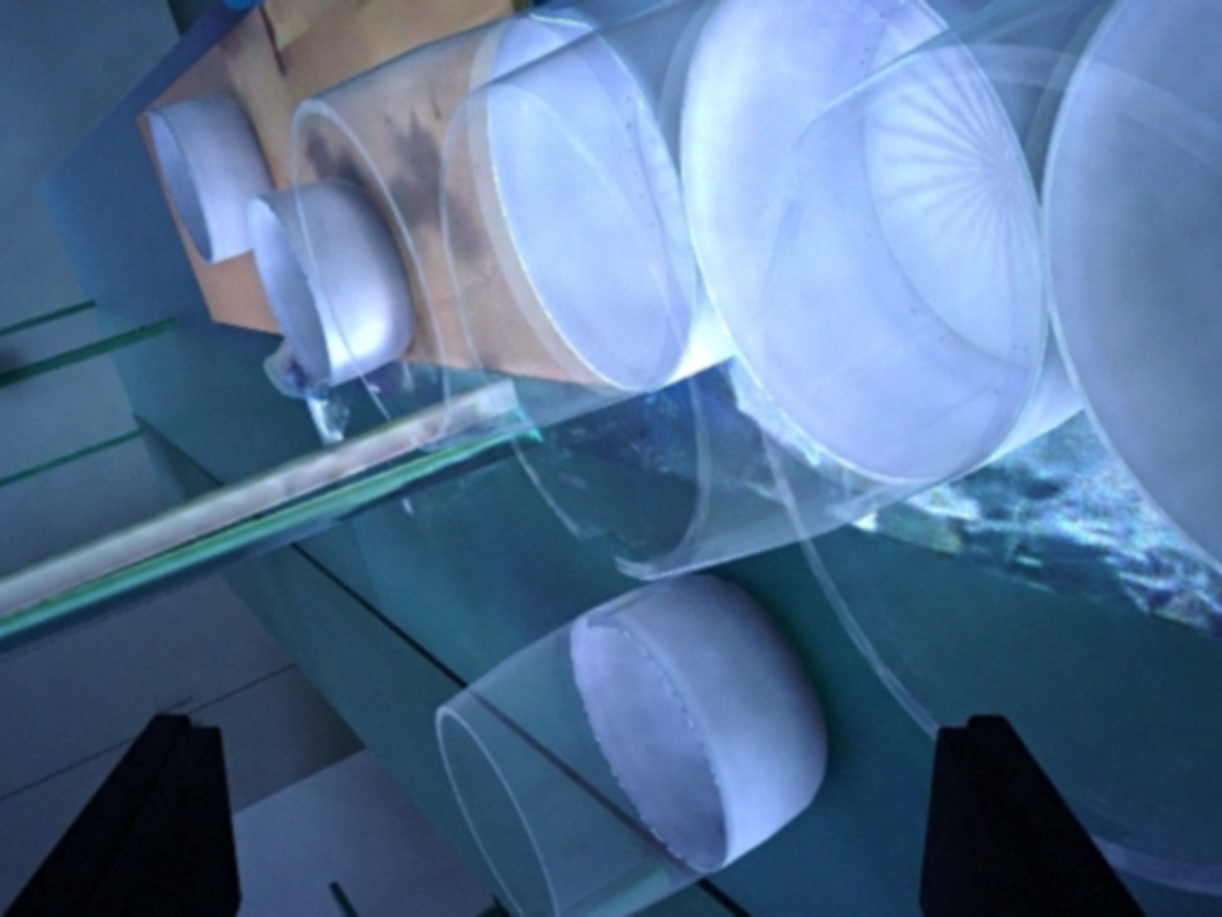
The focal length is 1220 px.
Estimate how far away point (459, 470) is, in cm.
85.0
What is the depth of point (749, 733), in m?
0.637
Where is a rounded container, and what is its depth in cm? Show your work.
Pixel: (705, 767)
Opposite edges: (572, 621), (704, 876)
Span in pixels = √((704 − 572)² + (876 − 621)²) = 287 px
Actual span ≈ 15.2 cm
Depth = focal length × actual span / span in pixels = 1220 × 15.2 / 287 = 64.6 cm
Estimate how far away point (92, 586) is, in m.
0.752
